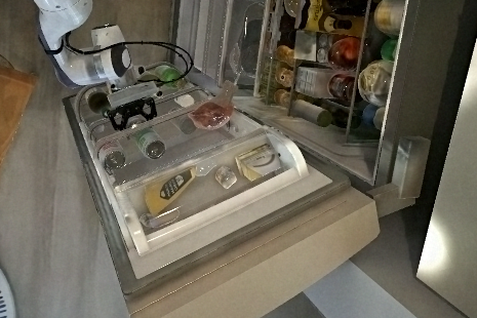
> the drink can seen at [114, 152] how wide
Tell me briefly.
Looks like 0.06 m.
